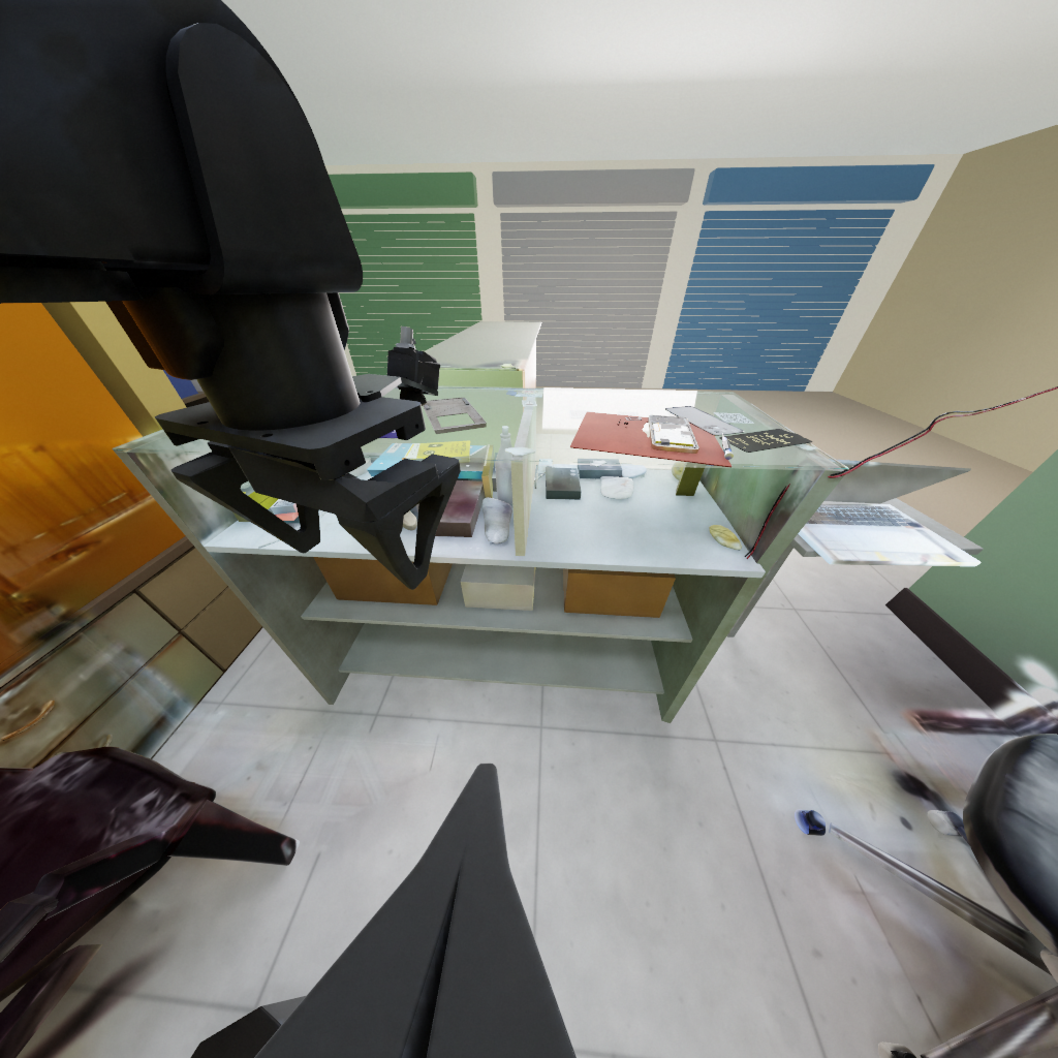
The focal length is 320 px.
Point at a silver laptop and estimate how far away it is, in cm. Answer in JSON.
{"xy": [868, 528], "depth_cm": 81.5}
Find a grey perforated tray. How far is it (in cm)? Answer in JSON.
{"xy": [460, 404], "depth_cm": 75.2}
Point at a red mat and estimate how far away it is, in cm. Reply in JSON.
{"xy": [591, 433], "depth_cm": 62.3}
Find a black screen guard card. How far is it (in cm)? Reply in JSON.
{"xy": [746, 443], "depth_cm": 58.6}
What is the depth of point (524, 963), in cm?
3.9
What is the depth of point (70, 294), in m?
0.078
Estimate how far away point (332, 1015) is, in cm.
3.5
